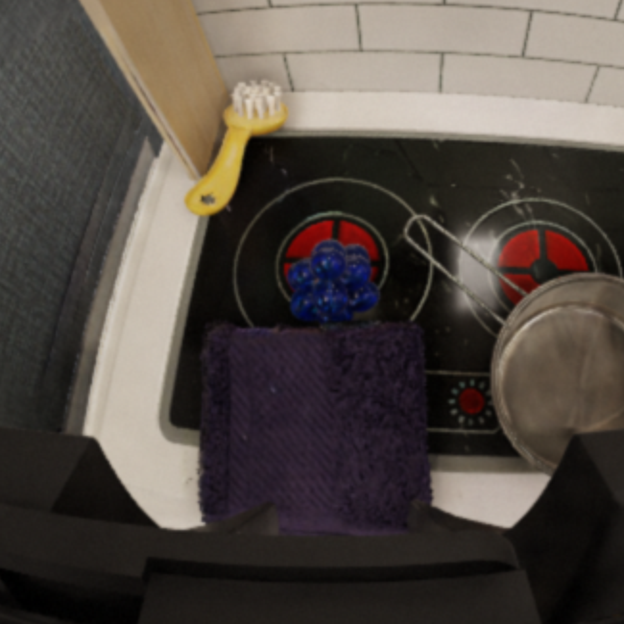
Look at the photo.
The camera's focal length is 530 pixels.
camera-to-yellow brush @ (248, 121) distance (mm): 306
jaw tips to the pan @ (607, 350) forward along the tool axis (mm): 98
axial distance tip to the blue grape bunch toy (mm): 115
sideways alignment to the blue grape bunch toy (mm): left 4
the yellow brush side relative to gripper (left/right): left
sideways offset of the pan from fingertips (mm): right 134
Gripper-view vertical move to the yellow brush: up
